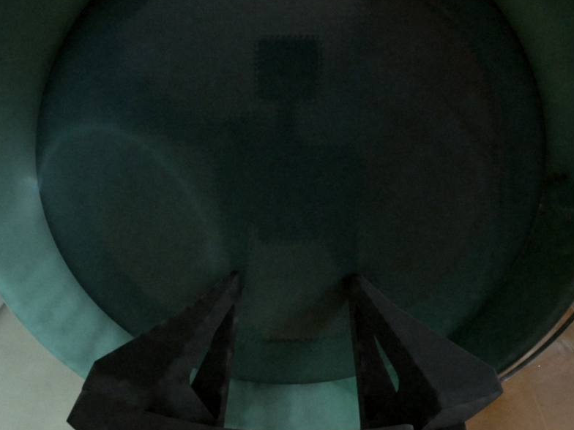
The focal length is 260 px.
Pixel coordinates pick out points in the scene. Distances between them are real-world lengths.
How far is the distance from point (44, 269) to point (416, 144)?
0.186 m

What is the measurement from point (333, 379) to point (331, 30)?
0.685 feet

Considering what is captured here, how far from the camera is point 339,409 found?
0.150 m

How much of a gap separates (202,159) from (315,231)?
0.050 meters

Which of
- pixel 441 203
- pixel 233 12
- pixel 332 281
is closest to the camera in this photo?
pixel 233 12

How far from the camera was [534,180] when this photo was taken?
0.086m

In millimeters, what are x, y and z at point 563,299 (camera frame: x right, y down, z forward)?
(138, 40, 74)

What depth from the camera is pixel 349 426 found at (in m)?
0.137

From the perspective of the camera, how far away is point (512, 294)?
10.9 cm

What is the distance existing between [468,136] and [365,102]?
1.72 inches

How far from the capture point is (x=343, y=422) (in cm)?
14.1

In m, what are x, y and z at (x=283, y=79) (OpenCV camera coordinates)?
(-0.001, -0.042, 0.073)

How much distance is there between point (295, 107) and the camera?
0.078 meters

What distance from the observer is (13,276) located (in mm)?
76

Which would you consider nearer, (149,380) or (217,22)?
(149,380)

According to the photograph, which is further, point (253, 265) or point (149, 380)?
point (253, 265)

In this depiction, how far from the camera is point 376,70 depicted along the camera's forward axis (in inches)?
2.80

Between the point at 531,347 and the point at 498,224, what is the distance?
7.7 cm

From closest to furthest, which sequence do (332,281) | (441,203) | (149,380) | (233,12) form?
(149,380) < (233,12) < (441,203) < (332,281)

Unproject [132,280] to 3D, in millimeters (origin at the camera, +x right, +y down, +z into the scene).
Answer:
(-80, 33, 117)

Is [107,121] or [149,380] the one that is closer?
[149,380]

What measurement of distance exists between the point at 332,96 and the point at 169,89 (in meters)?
0.053

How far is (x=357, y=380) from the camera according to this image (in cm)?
8.9
